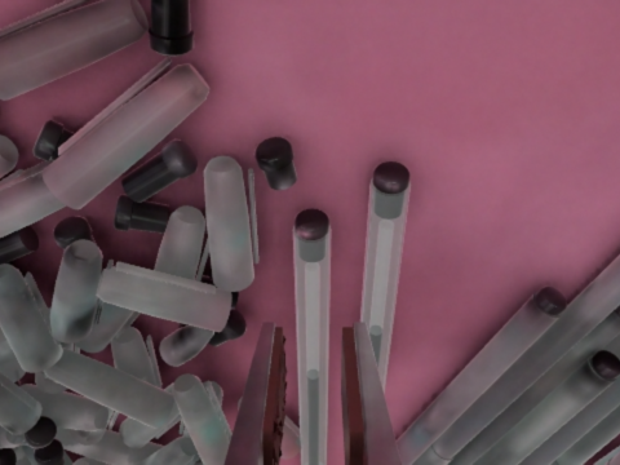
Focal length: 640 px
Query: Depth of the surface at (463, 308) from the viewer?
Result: 189 millimeters
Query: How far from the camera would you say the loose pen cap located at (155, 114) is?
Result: 126 millimeters
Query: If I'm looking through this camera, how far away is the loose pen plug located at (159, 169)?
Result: 140 millimeters
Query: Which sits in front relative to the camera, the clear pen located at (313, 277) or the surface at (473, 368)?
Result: the clear pen located at (313, 277)
